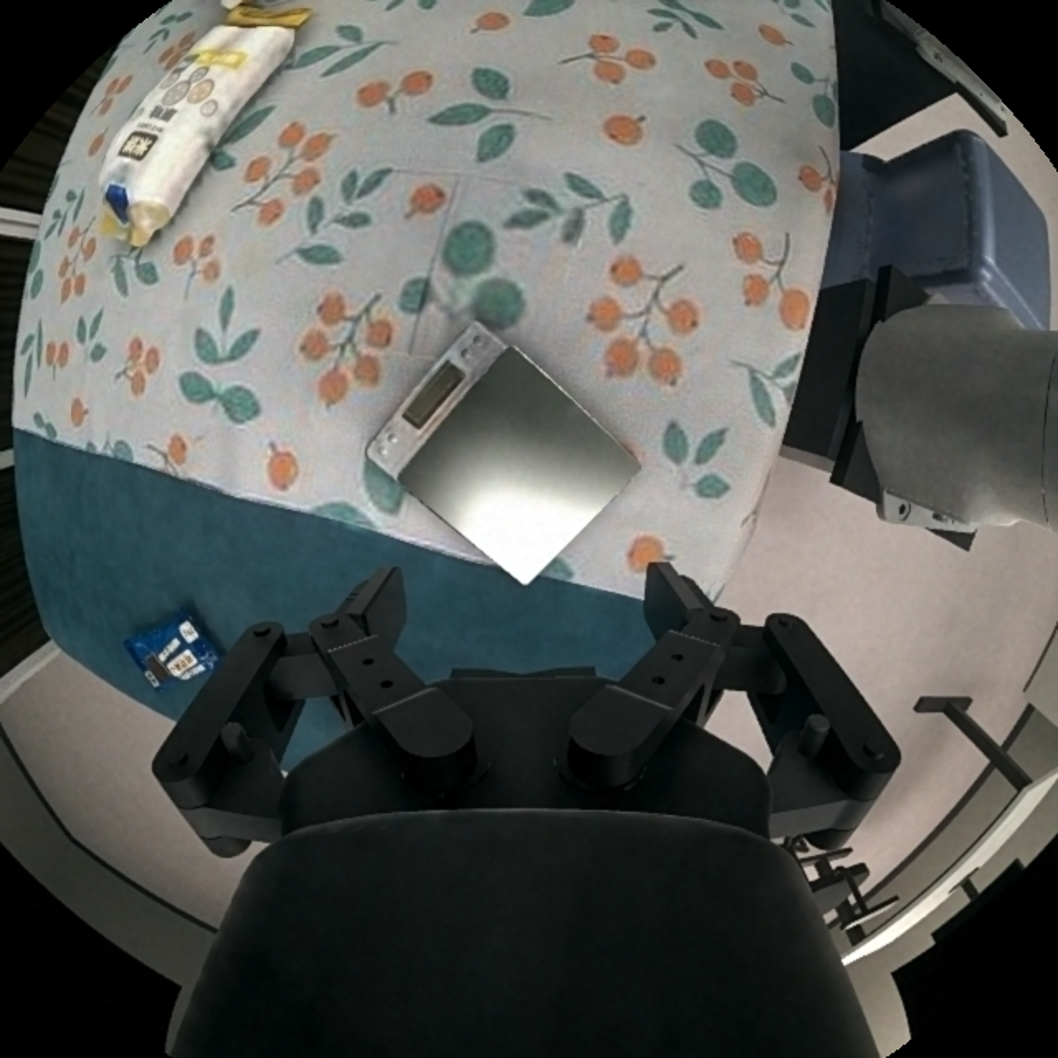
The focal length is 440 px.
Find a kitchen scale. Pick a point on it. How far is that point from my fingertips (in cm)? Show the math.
Where the fingertips would meet: at (524, 583), depth ≈ 15.7 cm
Kitchen scale: at (490, 397), depth ≈ 22.3 cm
Forward = object depth − fingertip depth = 22.3 − 15.7 = 6.6 cm
Right of the fingertips ≈ -1.9 cm
Down from the fingertips ≈ -8.8 cm
Total distance = √(forward² + right² + down²) = √(6.6² + (-1.9)² + (-8.8)²) = 11.2 cm
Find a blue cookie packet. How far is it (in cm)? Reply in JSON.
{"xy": [159, 648], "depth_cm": 26.8}
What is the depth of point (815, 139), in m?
0.175
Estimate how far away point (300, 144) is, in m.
0.180
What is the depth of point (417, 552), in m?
0.268
